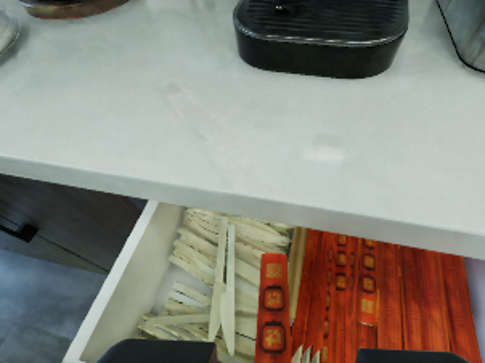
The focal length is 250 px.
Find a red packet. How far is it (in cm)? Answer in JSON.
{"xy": [277, 305], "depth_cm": 17.6}
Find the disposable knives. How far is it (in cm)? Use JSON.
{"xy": [248, 347], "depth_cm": 27.2}
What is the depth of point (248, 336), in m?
0.291
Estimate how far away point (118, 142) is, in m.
0.249
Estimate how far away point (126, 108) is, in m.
0.276
